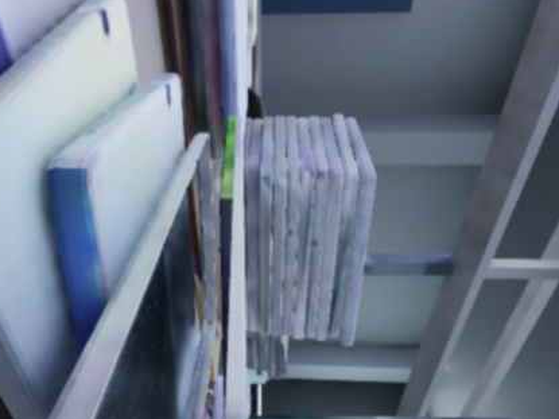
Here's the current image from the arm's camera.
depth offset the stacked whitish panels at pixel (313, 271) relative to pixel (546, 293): -72 cm
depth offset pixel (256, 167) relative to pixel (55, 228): 39 cm
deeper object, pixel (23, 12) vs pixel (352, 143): pixel (352, 143)
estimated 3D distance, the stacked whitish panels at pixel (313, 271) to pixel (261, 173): 14 cm
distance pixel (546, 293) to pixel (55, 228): 139 cm
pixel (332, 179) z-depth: 50 cm
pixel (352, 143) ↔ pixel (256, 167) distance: 11 cm
